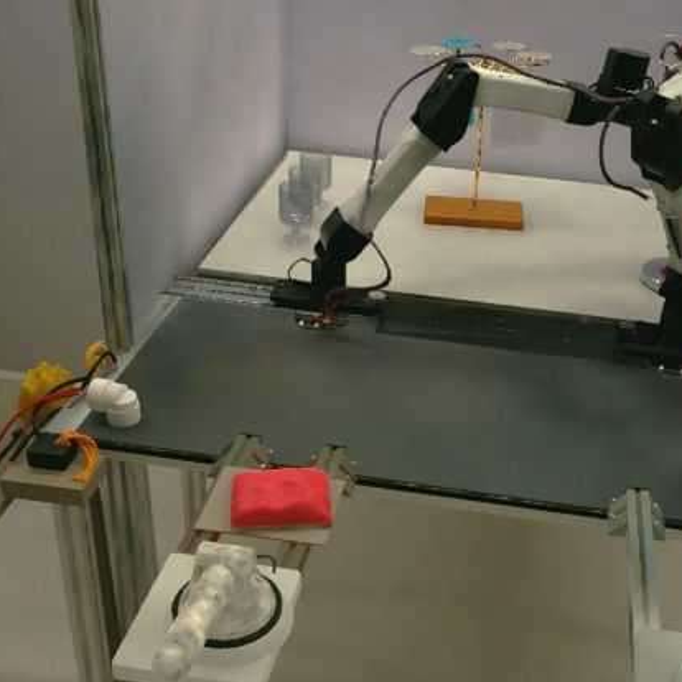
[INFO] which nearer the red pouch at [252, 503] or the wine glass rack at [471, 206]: the red pouch
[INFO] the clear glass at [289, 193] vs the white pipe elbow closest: the white pipe elbow
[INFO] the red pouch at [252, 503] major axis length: 12 cm
